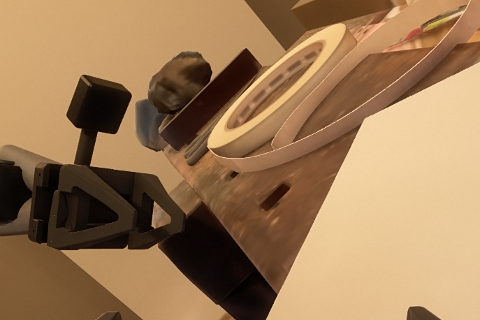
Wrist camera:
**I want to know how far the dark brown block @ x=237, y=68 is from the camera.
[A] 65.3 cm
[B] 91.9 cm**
B

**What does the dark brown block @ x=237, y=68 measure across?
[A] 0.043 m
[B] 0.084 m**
A

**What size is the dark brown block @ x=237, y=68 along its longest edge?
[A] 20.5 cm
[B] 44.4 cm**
A

